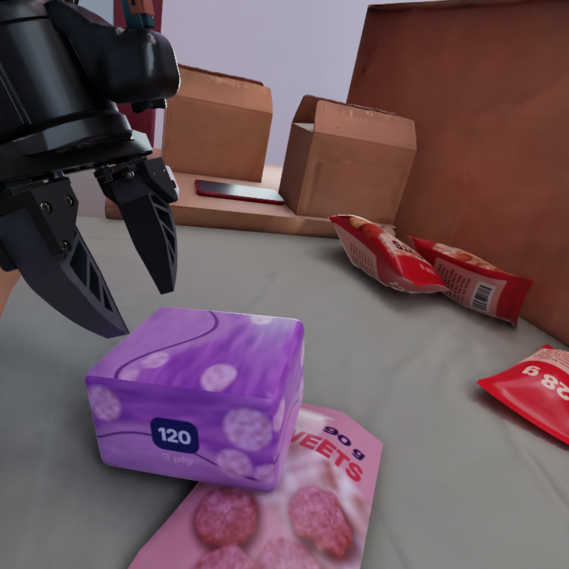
From the camera's point of view, is the brown cardboard box at (324, 148) or the open brown box at (223, 144) farther away? Answer: the open brown box
I need to know which is nearer the camera, the phone at (253, 195) or the red snack bag at (367, 239). Answer: the red snack bag
I want to know how far the spot at (452, 484) is from the camera. Answer: 12.4 in
Roughly how far is the spot at (138, 108) from the open brown box at (223, 144) in the actual scene? Answer: 26.2 in
So how far away from us is the spot at (469, 18) in this picture? Answer: 27.9 in
